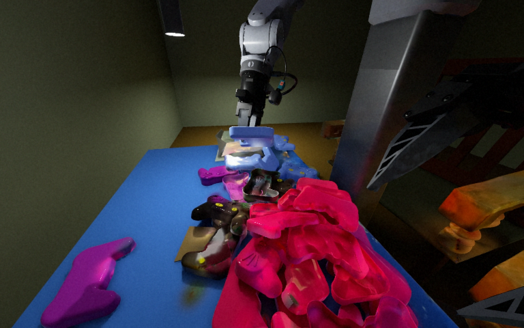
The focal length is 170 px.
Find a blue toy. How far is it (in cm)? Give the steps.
Pixel: (267, 137)
Edges: (230, 136), (273, 136)
Apparent span = 273 - 230 = 43 px
Actual span ~ 8.3 cm
Distance from the camera = focal length * actual span / apparent span = 170 * 8.3 / 43 = 32.8 cm
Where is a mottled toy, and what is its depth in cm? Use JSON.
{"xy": [263, 179], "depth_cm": 48.4}
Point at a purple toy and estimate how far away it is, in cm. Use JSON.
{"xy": [80, 285], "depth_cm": 25.4}
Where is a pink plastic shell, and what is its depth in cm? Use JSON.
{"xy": [342, 244], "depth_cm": 28.9}
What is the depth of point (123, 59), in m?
1.131
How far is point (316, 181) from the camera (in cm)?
47.5
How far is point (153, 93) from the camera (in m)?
1.546
